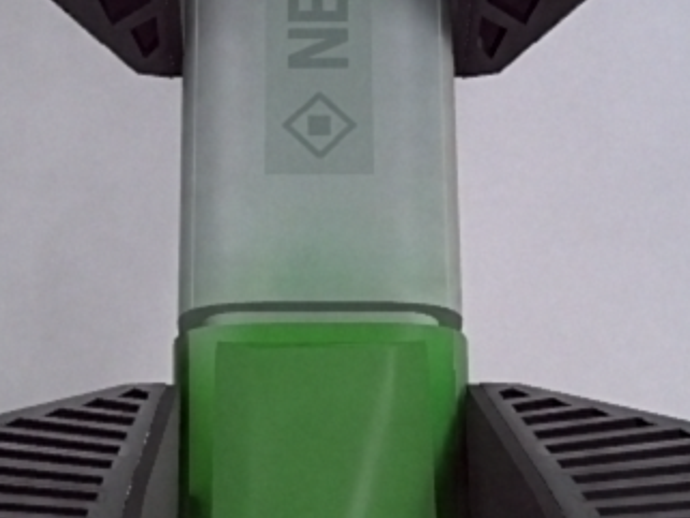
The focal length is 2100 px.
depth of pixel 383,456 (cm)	16.1
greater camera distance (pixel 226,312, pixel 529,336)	pixel 529,336
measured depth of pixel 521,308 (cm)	35.6
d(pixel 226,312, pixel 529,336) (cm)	18.7
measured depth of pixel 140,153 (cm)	36.5
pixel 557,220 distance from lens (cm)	36.2
